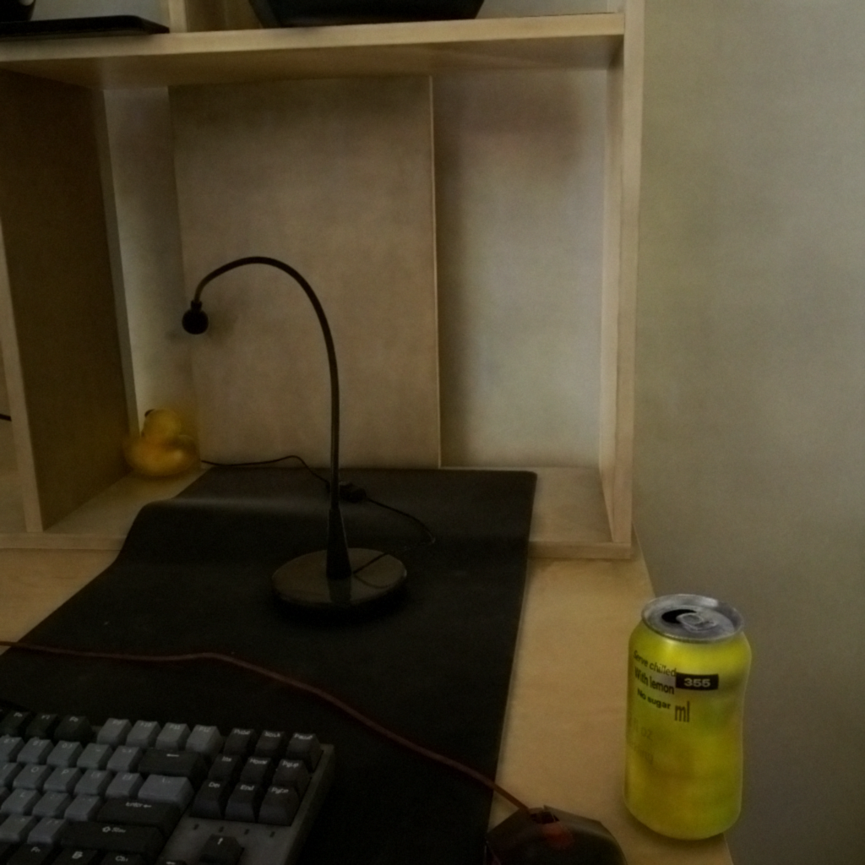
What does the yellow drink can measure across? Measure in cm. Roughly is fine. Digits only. 6
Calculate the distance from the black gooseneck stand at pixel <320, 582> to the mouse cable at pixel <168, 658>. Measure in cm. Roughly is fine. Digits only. 15
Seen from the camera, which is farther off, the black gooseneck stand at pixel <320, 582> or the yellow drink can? black gooseneck stand
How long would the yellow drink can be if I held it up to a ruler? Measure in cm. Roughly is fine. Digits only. 13
